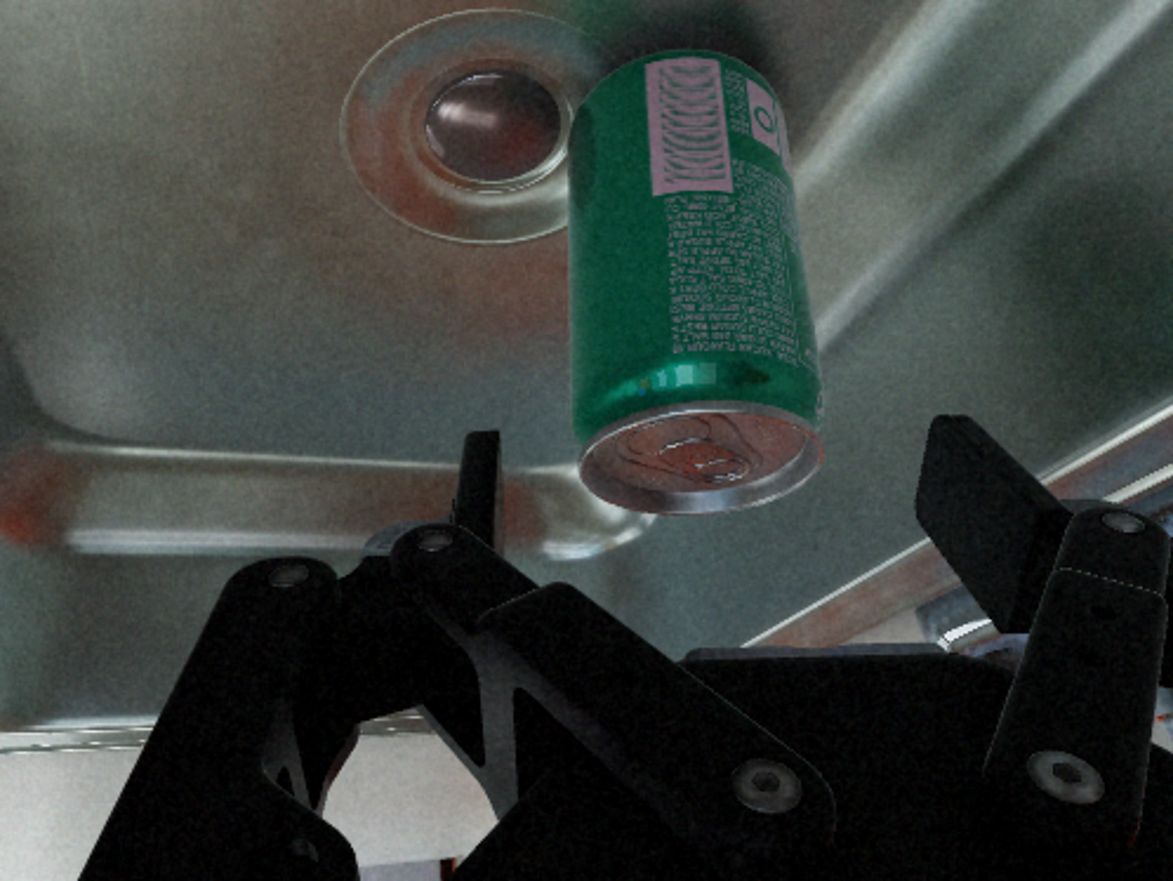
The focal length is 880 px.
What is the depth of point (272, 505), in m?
0.387
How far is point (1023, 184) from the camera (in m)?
0.215
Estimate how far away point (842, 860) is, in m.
0.075
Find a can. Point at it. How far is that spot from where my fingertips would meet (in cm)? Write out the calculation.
Where the fingertips would meet: at (705, 444), depth ≈ 17.1 cm
Can: at (644, 149), depth ≈ 19.9 cm
Ahead = object depth − fingertip depth = 19.9 − 17.1 = 2.8 cm
Right of the fingertips ≈ -0.9 cm
Down from the fingertips ≈ -6.8 cm
Straight-line distance = √(ahead² + right² + down²) = √(2.8² + (-0.9)² + (-6.8)²) = 7.4 cm
